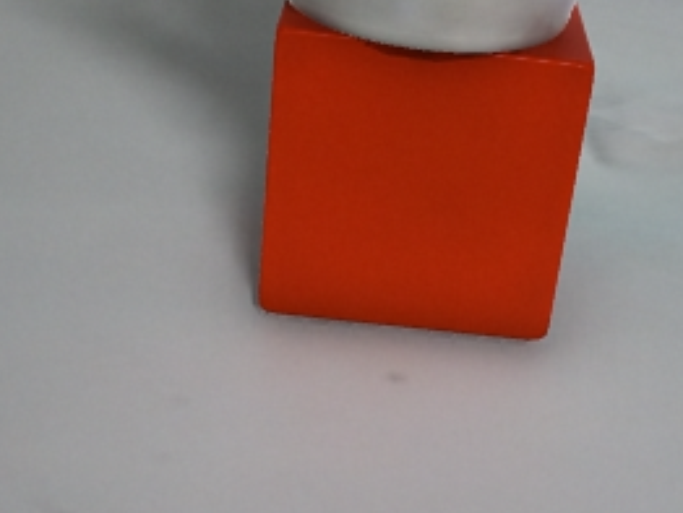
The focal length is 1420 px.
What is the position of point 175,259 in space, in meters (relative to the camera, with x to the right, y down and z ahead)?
(-0.030, 0.001, 0.258)

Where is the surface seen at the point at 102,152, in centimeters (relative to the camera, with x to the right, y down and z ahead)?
(-4.9, -2.1, 29.7)

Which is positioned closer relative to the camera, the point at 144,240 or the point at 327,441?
the point at 327,441

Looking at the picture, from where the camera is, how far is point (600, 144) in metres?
0.328

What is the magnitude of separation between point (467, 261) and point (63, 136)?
0.107 meters

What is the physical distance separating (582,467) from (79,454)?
73mm

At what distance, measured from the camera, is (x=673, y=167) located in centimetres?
31.9

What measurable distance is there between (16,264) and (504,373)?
0.087m

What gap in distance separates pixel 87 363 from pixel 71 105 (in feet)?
0.357

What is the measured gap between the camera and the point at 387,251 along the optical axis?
23.4 centimetres

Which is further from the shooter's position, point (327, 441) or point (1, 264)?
point (1, 264)

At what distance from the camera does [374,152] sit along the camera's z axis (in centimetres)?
22.7

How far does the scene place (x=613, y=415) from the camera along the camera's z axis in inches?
8.78

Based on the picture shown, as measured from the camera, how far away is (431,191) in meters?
0.229

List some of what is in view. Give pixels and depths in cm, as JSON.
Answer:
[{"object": "red block", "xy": [434, 196], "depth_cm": 22.9}]

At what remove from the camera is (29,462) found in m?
0.200

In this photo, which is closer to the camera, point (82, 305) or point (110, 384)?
point (110, 384)

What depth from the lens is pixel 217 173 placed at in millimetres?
293
